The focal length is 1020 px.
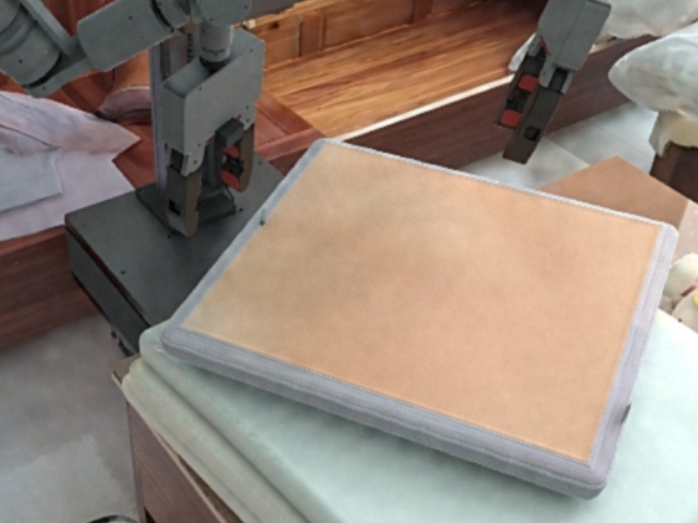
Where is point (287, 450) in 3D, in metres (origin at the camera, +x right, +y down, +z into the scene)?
(-0.092, 0.278, 1.496)

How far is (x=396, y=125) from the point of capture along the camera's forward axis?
9.405 feet

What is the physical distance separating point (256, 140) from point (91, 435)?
0.889 meters

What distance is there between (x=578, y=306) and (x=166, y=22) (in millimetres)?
801

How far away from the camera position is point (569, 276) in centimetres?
174.4

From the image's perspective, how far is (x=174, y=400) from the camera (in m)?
1.622

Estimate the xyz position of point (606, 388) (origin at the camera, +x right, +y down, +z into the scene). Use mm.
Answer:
(371, 187, 1542)

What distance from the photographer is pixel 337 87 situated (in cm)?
340.1

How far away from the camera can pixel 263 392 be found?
158.3 cm

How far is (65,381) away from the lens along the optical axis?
2.441m

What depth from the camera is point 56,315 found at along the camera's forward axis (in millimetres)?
2476

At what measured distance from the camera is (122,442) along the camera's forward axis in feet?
7.552

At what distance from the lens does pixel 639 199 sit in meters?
2.371

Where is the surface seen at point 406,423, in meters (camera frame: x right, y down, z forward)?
(0.080, 0.233, 1.471)

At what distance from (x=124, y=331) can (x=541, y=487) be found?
106.3cm
